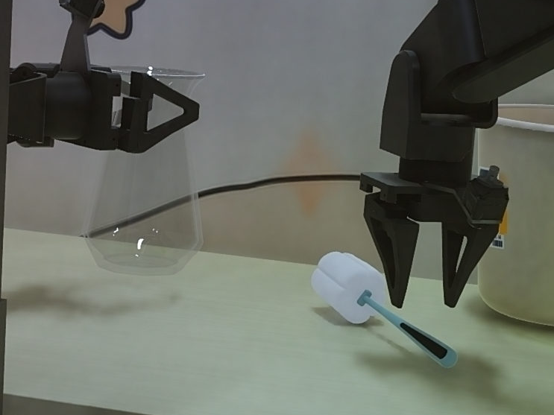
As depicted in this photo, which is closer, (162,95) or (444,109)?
(444,109)

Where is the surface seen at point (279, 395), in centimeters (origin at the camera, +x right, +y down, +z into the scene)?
(0.2, 13.4, 131.2)

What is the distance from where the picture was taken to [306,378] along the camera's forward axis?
136.6 cm

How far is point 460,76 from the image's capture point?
1349mm

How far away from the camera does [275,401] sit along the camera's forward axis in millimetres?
1295

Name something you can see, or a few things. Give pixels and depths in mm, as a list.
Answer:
- sponge cup brush [353,292]: 1555 mm

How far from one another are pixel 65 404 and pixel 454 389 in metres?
0.293

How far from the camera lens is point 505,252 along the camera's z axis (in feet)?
5.254

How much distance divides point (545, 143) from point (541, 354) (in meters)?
0.185

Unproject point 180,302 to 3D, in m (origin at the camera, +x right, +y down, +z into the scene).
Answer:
(-0.084, 0.083, 1.609)

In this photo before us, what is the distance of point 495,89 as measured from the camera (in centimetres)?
135.9

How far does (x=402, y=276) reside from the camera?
4.667 feet

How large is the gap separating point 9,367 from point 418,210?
328mm

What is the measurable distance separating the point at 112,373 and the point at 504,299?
0.417 metres

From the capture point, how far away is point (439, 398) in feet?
4.368

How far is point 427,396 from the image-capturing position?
1334 mm

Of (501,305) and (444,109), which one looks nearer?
(444,109)
